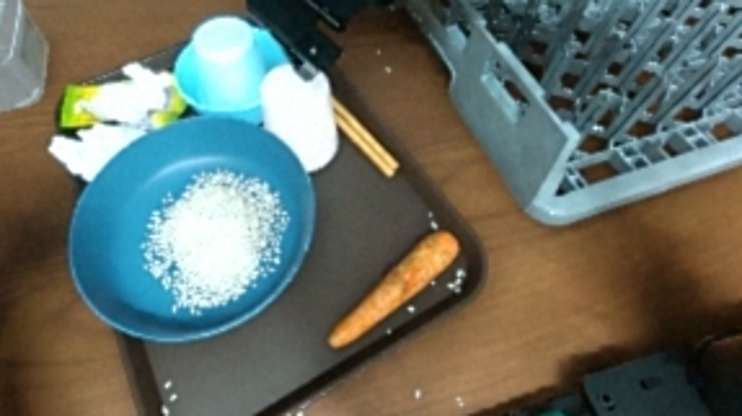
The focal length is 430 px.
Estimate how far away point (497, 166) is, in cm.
42.1
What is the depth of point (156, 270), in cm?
38.0
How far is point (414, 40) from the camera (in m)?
0.53
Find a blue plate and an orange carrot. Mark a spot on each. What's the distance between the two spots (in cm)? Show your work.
Blue plate: at (197, 145), depth ≈ 42.9 cm
Orange carrot: at (445, 246), depth ≈ 35.3 cm
Difference across the image ≈ 23.8 cm
Depth difference = 42.9 - 35.3 = 7.6 cm
Total distance = sqrt(difference across the image^2 + depth difference^2) = sqrt(23.8^2 + 7.6^2) = 25.0 cm
